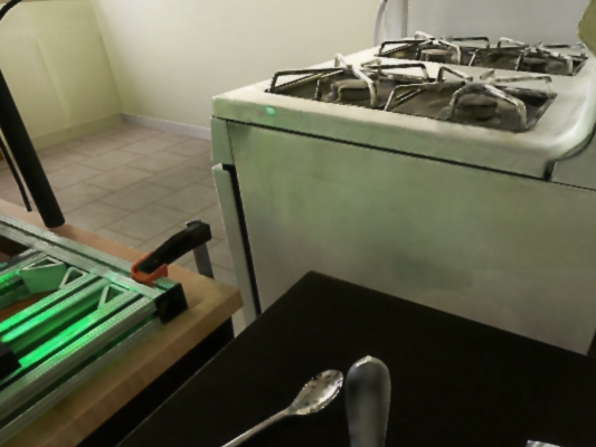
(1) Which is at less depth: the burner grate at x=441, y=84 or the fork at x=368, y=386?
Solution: fork
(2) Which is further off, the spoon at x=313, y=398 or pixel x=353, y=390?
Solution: spoon at x=313, y=398
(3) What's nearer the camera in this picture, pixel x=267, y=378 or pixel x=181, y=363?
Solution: pixel x=267, y=378
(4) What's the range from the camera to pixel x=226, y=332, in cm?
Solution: 62.8
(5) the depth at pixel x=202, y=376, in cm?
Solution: 46.4
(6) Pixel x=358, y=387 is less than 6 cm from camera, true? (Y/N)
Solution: N.
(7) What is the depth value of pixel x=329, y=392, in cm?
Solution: 41.5
